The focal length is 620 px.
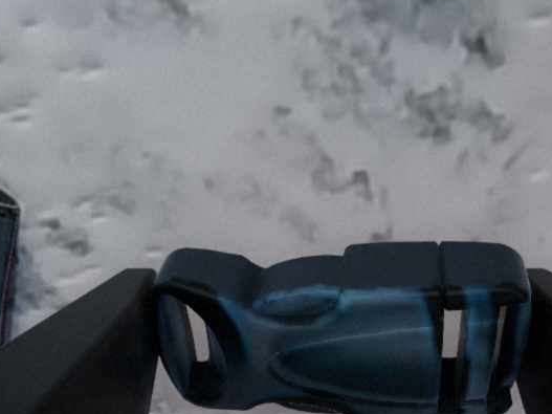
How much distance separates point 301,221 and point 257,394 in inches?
1.25

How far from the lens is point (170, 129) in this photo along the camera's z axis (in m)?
0.098

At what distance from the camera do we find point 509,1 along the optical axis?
89mm

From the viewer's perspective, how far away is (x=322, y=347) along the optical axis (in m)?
0.073

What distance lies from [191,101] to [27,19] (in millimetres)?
27

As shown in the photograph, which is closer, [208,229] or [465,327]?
[465,327]

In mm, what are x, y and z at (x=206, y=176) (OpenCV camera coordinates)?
(-11, -5, 100)

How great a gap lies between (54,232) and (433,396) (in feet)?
0.215

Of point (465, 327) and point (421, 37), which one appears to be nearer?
point (465, 327)

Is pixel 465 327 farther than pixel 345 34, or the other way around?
pixel 345 34

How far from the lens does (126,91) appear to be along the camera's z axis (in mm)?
96

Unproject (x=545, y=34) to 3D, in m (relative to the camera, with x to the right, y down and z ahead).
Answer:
(0.039, -0.025, 0.090)

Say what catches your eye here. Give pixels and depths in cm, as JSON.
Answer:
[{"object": "black plastic buckle", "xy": [376, 355], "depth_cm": 7.2}]

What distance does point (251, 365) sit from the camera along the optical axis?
0.250 ft

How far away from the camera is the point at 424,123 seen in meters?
0.095

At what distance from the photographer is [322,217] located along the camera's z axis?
0.333 ft

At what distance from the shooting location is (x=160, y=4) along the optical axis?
0.300 feet

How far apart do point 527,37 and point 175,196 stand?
5.9 cm
